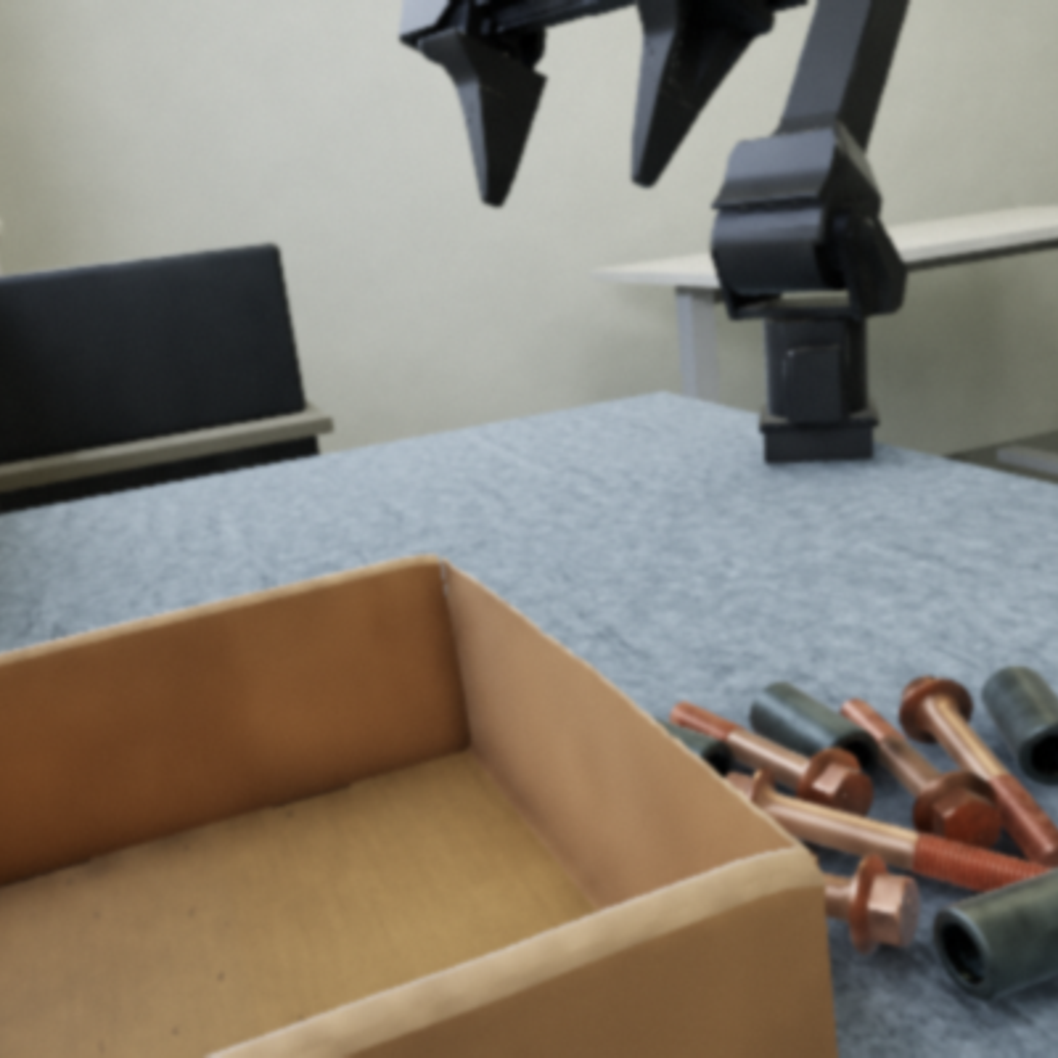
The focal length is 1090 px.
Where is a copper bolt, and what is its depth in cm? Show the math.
Location: (882, 900)
Edges: (869, 854), (875, 949)
Size in pixels = sqrt((875 - 869)^2 + (949 - 854)^2) = 95 px
Actual size: about 1.9 cm
Distance from the camera = focal length * actual size / size in pixels = 1090 * 1.9 / 95 = 21.8 cm
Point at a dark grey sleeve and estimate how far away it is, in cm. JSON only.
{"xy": [1024, 927], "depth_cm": 20.8}
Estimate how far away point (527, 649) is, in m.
0.27
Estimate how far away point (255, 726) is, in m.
0.30
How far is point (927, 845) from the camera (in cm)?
24.4
